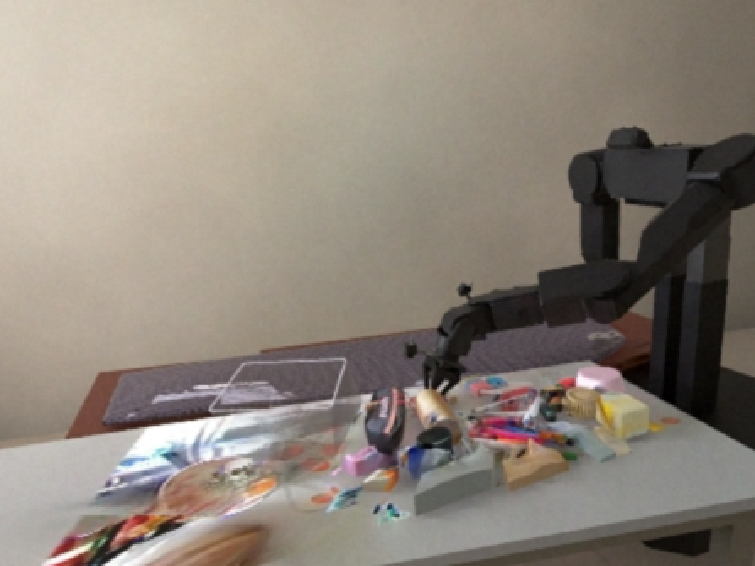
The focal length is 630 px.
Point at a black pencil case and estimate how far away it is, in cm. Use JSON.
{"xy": [385, 424], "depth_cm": 125.7}
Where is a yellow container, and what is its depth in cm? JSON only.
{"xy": [630, 418], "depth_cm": 120.4}
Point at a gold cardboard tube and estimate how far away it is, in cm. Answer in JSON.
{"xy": [431, 413], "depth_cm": 128.4}
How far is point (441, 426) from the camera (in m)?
1.243
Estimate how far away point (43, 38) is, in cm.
218.2
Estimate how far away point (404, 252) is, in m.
2.585
